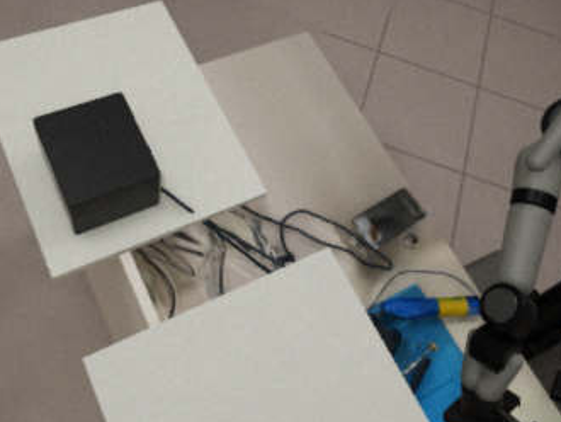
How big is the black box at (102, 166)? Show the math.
True span ≈ 17.4 cm
Endpoints: (77, 104), (123, 217)
Apparent span = √((123 - 77)² + (217 - 104)²) = 122 px
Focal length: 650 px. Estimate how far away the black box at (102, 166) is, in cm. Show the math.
Depth = focal length × true span / apparent span = 650 × 17.4 / 122 = 92.7 cm
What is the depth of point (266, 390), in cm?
86.6
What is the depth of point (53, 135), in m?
0.895
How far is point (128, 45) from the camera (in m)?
1.113
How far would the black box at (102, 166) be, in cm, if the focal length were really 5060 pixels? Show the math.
Depth = focal length × true span / apparent span = 5060 × 17.4 / 122 = 721.7 cm
